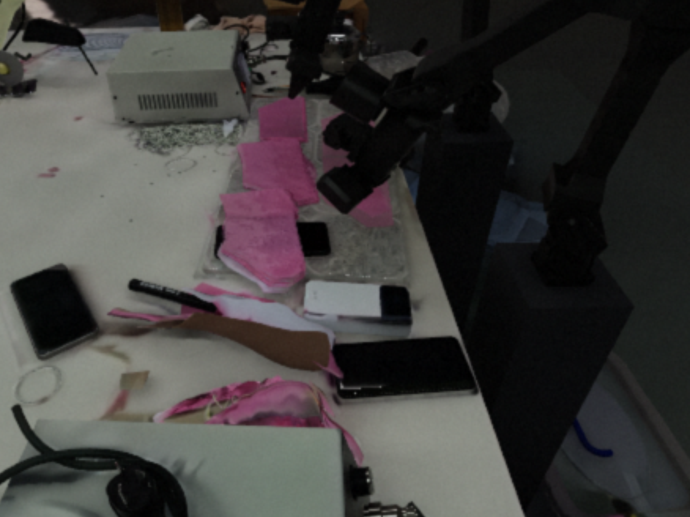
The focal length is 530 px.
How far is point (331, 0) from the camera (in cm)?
88.7
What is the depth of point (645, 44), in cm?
55.0
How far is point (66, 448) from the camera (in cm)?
43.5
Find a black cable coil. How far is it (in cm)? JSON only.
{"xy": [150, 489], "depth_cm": 38.0}
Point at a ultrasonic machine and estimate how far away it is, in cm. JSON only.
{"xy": [152, 78], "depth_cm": 110.9}
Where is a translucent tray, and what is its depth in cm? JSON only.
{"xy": [353, 264], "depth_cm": 77.9}
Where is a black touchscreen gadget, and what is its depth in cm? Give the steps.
Position in the image: (405, 364)
Edge pixels: (342, 371), (467, 362)
Span in the image = √((467 - 342)² + (371 - 362)²) = 125 px
Real span ≈ 15.1 cm
Distance = focal length × real span / span in the image = 530 × 15.1 / 125 = 64.0 cm
